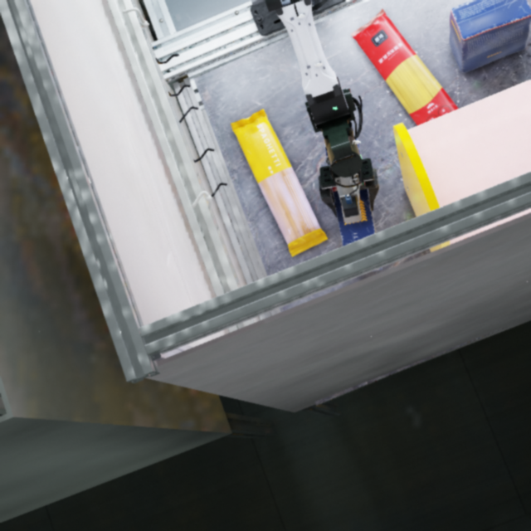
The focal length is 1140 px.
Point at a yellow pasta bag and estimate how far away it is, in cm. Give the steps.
Position in the image: (304, 236)
Edge pixels: (246, 118), (310, 248)
Span in pixels = sqrt((310 - 246)^2 + (248 - 118)^2) = 145 px
True span: about 30.4 cm
Depth = focal length * true span / span in pixels = 1140 * 30.4 / 145 = 239.0 cm
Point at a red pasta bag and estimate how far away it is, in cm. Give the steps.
Position in the image: (383, 36)
Edge pixels: (387, 83), (420, 59)
Span in pixels = sqrt((420 - 387)^2 + (83 - 59)^2) = 41 px
True span: about 8.3 cm
Depth = focal length * true span / span in pixels = 1140 * 8.3 / 41 = 230.8 cm
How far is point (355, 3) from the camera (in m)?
2.42
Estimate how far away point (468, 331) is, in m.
2.05
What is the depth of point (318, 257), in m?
1.14
